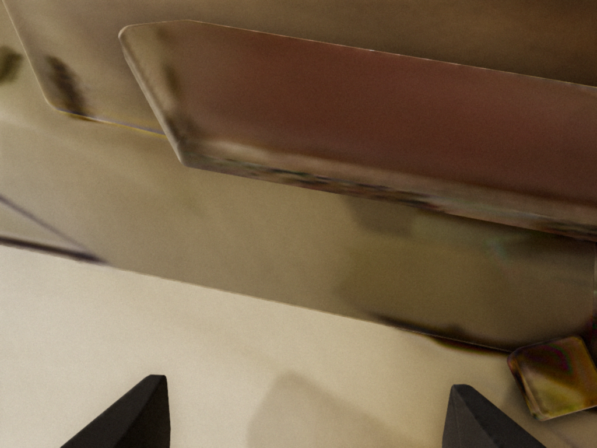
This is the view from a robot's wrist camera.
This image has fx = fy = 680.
Which one is closer up, the spot at [352, 246] or the reddish-brown panel at [286, 95]?

the reddish-brown panel at [286, 95]

Is the spot at [350, 254] less than 30 centimetres out from the lens?

yep

How far does the camera sit from the brown block at [558, 382]?

approx. 13.7 centimetres

From this vantage point, how far off is the spot at [336, 389]?

approx. 14.5 centimetres

